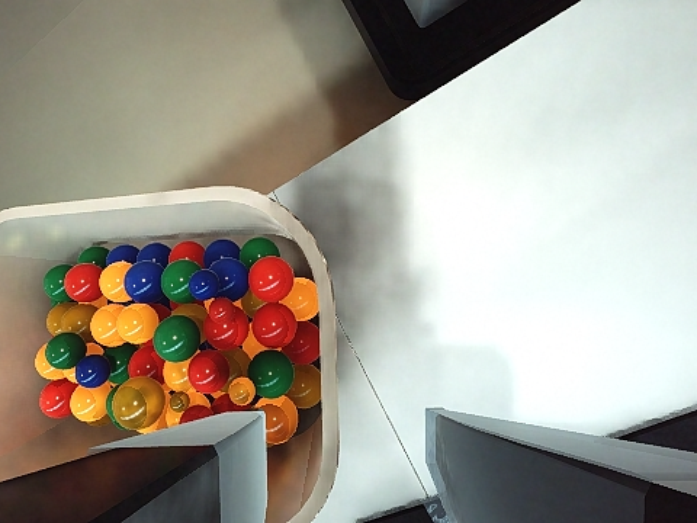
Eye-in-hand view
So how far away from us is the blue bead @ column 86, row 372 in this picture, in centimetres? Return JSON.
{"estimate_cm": 11.6}
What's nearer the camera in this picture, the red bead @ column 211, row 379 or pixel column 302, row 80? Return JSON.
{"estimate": "red bead @ column 211, row 379"}
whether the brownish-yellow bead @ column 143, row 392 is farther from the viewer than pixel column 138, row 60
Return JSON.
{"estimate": false}
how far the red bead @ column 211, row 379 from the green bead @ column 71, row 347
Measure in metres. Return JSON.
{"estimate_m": 0.066}
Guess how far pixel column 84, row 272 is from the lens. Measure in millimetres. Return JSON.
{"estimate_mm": 131}
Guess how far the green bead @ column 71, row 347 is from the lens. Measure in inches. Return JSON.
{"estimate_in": 4.6}
